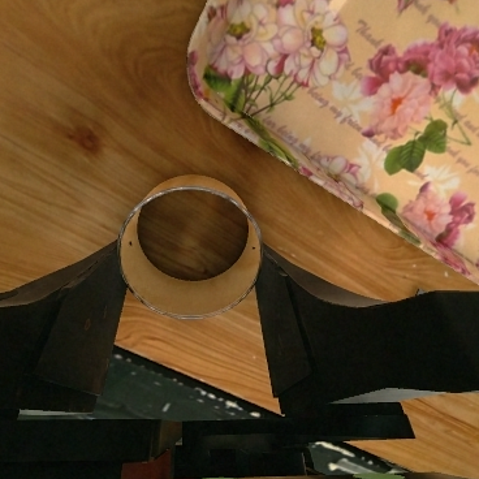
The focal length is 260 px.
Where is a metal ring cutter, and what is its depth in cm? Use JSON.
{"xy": [246, 270], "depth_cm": 14.7}
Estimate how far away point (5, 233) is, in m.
0.155
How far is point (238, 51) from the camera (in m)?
0.127
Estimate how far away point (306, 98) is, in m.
0.135
